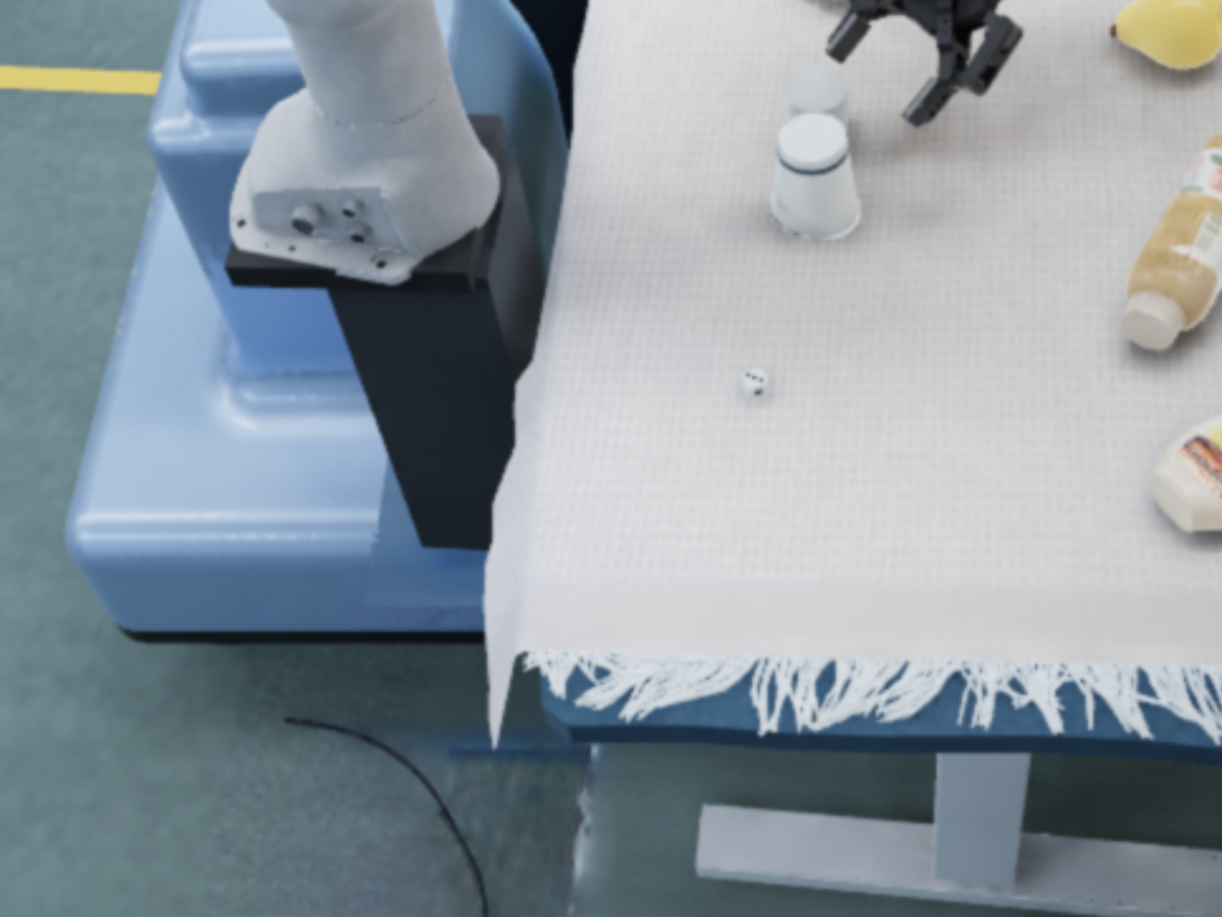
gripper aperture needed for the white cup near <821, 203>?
around 0.2 feet
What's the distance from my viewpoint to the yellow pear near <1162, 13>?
around 5.1 feet
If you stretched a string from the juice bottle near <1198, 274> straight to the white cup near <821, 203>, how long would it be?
around 0.9 feet
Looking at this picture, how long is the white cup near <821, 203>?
around 0.3 feet
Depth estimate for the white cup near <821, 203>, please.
around 4.9 feet
